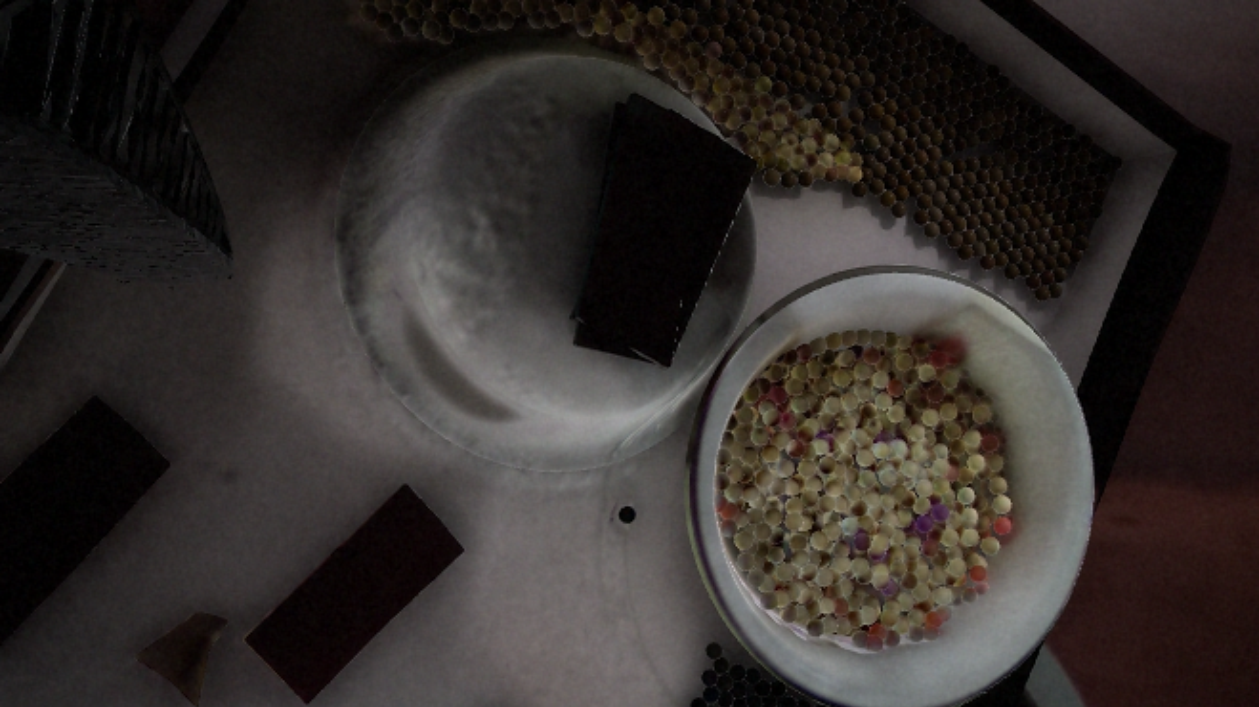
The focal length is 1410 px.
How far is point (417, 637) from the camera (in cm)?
34.2
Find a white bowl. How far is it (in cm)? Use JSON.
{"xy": [1040, 503], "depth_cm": 37.3}
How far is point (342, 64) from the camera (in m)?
0.34
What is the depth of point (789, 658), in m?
0.33
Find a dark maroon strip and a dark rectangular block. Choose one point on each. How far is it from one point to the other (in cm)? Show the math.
Dark maroon strip: at (119, 463), depth ≈ 31.4 cm
Dark rectangular block: at (650, 182), depth ≈ 31.9 cm
Gap across the image ≈ 13.4 cm
Depth gap = 31.9 − 31.4 = 0.5 cm
Distance = √(gap across the image² + depth gap²) = √(13.4² + 0.5²) = 13.4 cm
